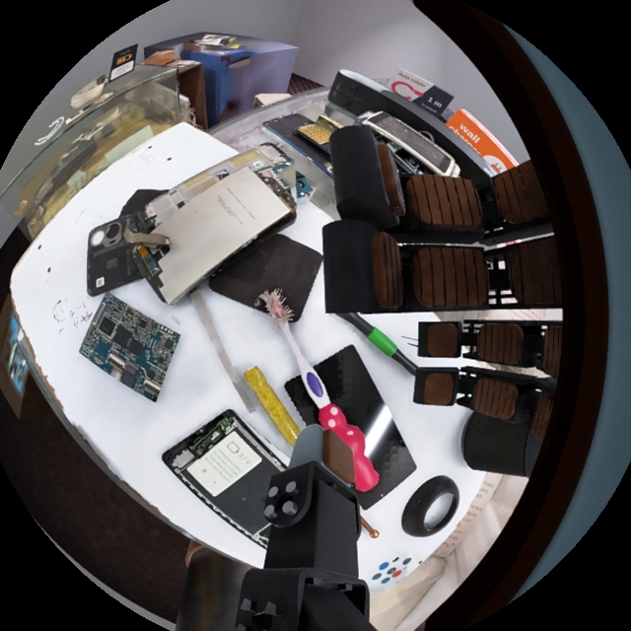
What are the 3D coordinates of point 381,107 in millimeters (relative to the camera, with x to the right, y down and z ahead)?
(116, -368, 301)

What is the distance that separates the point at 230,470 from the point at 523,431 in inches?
10.13

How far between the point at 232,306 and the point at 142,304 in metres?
0.082

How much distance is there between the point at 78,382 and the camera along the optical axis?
13.1 cm

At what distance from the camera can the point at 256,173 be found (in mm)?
210

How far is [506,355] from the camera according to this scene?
0.082m

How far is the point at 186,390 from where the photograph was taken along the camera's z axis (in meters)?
0.163

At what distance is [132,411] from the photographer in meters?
0.143

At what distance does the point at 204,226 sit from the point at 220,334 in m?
0.093

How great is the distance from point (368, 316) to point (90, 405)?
0.893ft

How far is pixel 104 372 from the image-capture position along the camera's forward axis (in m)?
0.143

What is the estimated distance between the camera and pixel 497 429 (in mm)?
171

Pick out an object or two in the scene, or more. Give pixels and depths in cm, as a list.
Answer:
- pink handled toothbrush [336,420]: 17.2 cm
- blue-green circuit board [138,360]: 15.4 cm
- thin metal strip [201,305]: 18.1 cm
- yellow handled screwdriver [271,409]: 16.4 cm
- dark blue phone [272,127]: 26.8 cm

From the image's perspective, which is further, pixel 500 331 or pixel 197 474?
pixel 197 474

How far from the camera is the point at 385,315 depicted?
230mm

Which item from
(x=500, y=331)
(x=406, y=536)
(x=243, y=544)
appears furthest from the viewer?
(x=406, y=536)

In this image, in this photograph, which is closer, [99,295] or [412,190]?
[412,190]

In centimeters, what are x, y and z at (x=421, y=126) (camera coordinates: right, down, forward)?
(18.4, -32.9, 29.6)
